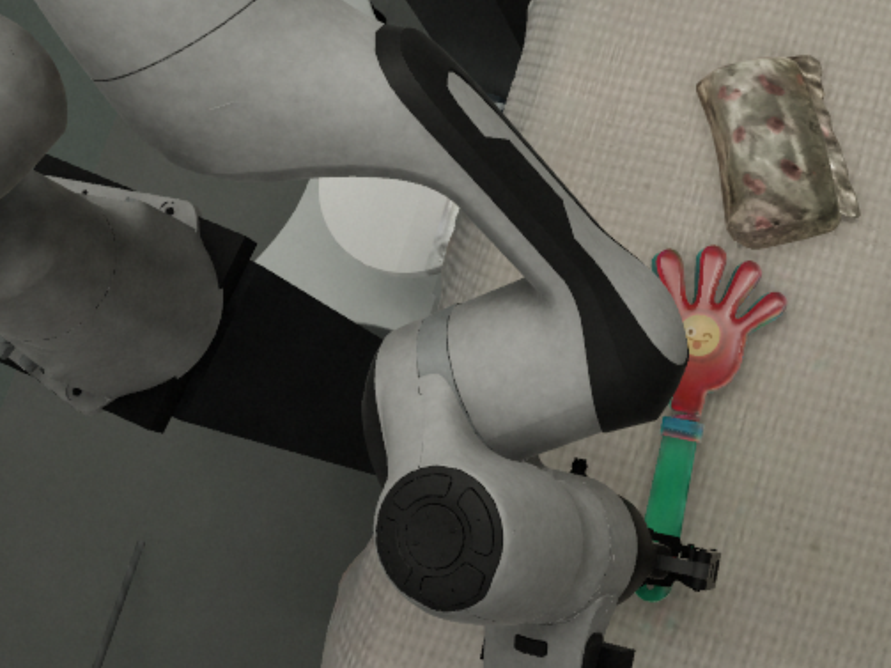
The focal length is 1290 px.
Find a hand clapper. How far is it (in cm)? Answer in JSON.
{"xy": [711, 332], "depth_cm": 98.7}
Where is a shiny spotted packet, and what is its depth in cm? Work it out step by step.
Position in the image: (762, 169)
Edge pixels: (752, 58), (798, 240)
Size in the image = sqrt((798 - 752)^2 + (240 - 58)^2) = 188 px
Physical size ≈ 14.9 cm
Depth = focal length * physical size / size in the image = 1290 * 14.9 / 188 = 102.2 cm
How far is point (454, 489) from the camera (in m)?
0.635
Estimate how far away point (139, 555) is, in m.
1.704
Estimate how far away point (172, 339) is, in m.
1.000
